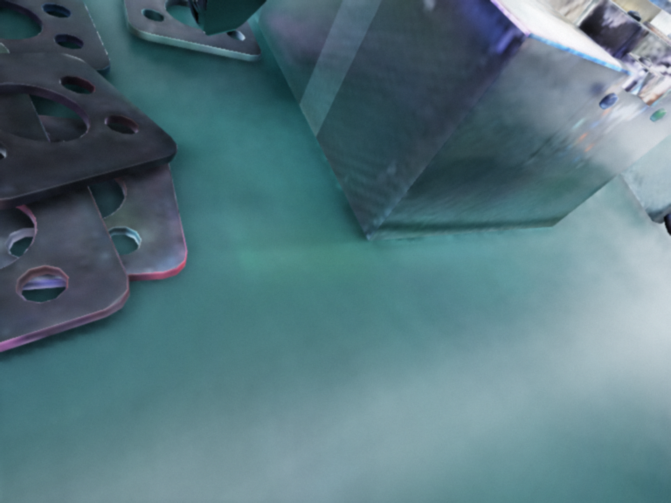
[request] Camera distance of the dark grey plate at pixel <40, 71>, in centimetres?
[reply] 11.8
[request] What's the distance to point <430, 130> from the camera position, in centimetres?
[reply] 12.2
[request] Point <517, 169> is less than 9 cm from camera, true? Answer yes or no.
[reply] no
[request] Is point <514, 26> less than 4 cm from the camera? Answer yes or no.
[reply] no
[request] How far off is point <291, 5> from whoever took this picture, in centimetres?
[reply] 18.7
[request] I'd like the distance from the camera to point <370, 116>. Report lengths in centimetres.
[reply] 14.5
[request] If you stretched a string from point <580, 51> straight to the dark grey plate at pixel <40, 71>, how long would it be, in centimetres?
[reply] 15.2
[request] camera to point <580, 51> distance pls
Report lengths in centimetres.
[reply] 10.7
